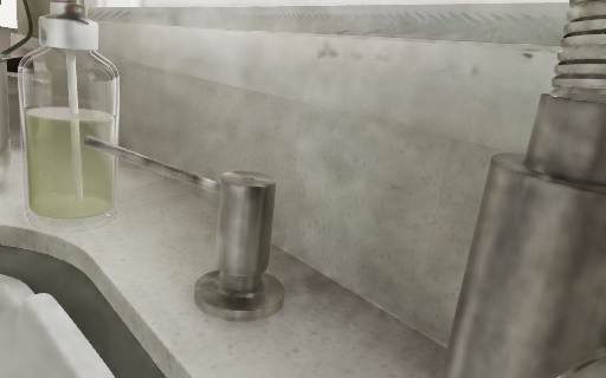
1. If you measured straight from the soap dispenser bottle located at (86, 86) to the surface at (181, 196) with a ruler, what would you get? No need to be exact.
Around 16 cm
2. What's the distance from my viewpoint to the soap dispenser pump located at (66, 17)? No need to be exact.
Around 32 cm
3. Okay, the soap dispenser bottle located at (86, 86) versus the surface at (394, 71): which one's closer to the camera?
The surface at (394, 71)
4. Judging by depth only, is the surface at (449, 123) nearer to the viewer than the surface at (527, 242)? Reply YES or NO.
NO
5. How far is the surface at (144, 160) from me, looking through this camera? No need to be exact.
Around 25 cm
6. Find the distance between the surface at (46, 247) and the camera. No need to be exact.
Around 35 cm
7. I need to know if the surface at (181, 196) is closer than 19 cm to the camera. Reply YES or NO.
NO
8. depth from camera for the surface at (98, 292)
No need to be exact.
Around 31 cm
